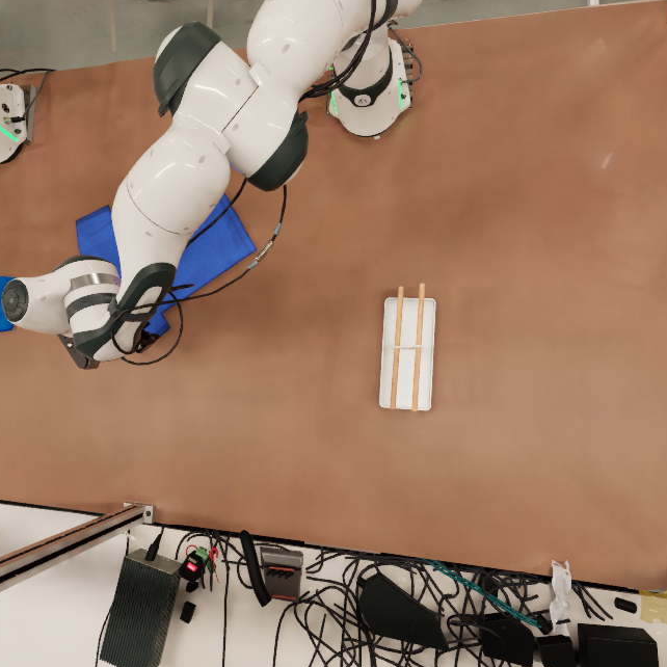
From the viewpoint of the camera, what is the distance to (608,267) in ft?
2.932

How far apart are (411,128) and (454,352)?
0.524 m

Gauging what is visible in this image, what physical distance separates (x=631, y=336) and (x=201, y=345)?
36.80 inches

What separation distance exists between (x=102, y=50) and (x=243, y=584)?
248.1 centimetres

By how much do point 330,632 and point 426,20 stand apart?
7.191 ft

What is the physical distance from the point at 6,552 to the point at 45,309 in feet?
2.724

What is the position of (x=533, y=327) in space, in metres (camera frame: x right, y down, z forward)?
(0.419, -0.011, 0.906)

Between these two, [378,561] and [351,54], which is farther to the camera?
[378,561]

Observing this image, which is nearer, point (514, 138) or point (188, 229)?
point (188, 229)

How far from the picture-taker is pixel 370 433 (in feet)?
3.091

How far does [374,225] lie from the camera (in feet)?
3.284

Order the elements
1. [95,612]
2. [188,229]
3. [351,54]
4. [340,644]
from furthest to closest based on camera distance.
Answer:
[95,612] → [340,644] → [351,54] → [188,229]

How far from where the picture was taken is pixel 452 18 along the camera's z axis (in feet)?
5.986

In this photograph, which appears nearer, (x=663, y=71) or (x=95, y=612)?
(x=663, y=71)

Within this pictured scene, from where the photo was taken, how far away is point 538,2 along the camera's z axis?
1762 mm

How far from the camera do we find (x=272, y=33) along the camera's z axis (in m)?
0.517

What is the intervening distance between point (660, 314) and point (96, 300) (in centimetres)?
104.5

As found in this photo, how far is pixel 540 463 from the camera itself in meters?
0.869

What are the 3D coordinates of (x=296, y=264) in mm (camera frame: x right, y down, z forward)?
(-85, -162, 1026)

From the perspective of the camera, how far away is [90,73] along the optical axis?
1.215 metres

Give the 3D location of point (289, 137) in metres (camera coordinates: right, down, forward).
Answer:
(-0.057, -0.256, 0.577)

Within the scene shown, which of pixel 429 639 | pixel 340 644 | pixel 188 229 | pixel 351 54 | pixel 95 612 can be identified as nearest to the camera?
pixel 188 229

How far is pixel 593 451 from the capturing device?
0.854 m
